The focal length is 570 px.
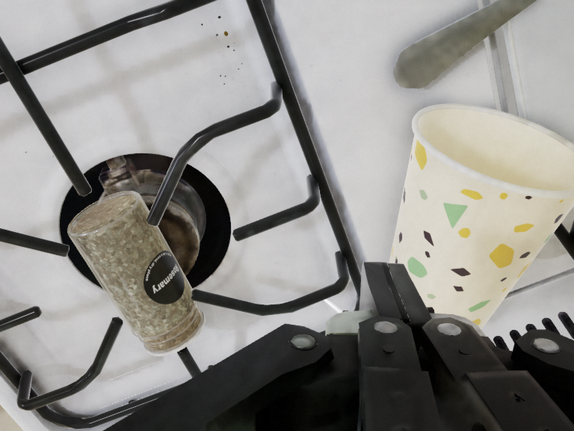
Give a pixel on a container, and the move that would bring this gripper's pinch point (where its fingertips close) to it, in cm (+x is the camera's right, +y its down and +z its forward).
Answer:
(149, 274), offset (-10.0, 0.8, 13.2)

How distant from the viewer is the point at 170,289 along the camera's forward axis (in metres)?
0.311

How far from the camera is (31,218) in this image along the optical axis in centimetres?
33.8

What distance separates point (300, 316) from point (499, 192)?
0.183 metres

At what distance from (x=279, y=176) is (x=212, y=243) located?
0.104 meters

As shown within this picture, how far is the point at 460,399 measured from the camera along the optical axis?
0.343ft

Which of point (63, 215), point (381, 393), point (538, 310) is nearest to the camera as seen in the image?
point (381, 393)

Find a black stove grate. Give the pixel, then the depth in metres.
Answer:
(347,266), 0.357 metres

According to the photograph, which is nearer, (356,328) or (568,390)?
(568,390)

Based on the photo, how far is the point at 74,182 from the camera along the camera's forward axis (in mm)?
278

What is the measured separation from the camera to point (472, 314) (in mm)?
303

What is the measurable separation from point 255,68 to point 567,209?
6.79 inches

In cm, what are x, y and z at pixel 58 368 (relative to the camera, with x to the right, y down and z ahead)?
(-15.4, 10.3, 38.8)

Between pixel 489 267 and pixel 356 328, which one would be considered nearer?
pixel 356 328

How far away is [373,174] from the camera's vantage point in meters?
0.330

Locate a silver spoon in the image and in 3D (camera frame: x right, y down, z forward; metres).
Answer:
(414, 66), at (0.066, -0.077, 0.297)

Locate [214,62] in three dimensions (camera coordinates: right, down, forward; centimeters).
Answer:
(-3.9, -8.3, 31.1)

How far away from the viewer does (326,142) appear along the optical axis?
0.316 metres

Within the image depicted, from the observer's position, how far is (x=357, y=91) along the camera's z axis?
305 millimetres

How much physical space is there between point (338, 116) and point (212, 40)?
7.9 centimetres
